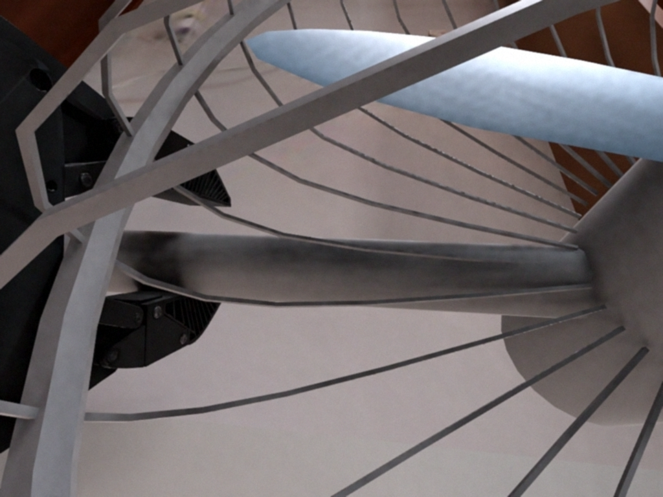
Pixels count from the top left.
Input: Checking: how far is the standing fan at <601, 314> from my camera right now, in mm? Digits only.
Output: 127
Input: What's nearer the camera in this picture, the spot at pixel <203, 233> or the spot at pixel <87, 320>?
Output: spot at pixel <87, 320>
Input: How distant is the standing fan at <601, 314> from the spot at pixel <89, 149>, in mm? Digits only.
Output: 195
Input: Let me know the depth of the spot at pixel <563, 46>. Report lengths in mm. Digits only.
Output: 614
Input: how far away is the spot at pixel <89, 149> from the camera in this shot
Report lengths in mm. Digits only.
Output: 107
